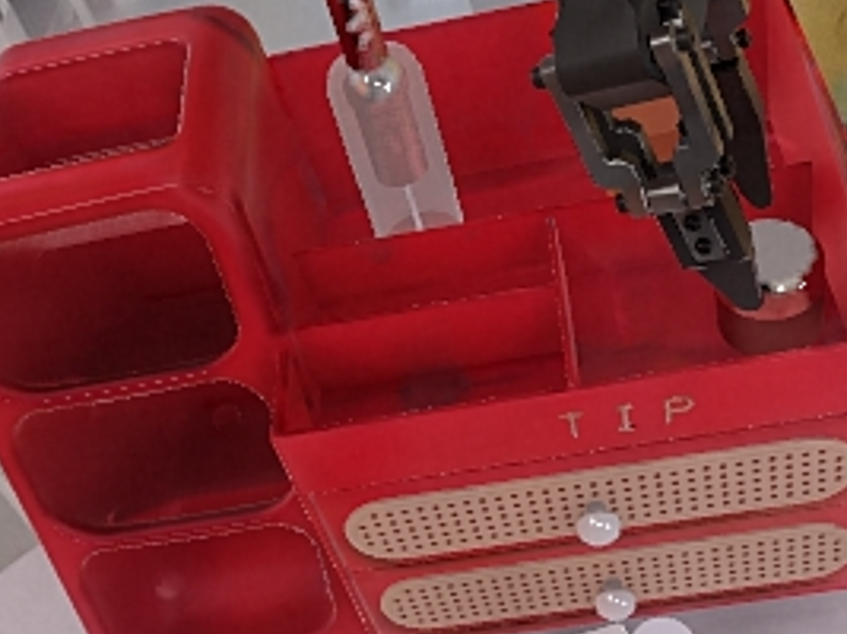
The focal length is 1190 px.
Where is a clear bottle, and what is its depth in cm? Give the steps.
Pixel: (398, 153)
Edge pixels: (349, 155), (437, 128)
Size in the image = sqrt((437 - 349)^2 + (155 - 128)^2) = 92 px
True size ≈ 3.7 cm
Distance from the camera = focal length * true size / size in the image = 1190 * 3.7 / 92 = 47.9 cm
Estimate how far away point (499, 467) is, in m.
0.436
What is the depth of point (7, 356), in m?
0.482
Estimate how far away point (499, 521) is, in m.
0.457
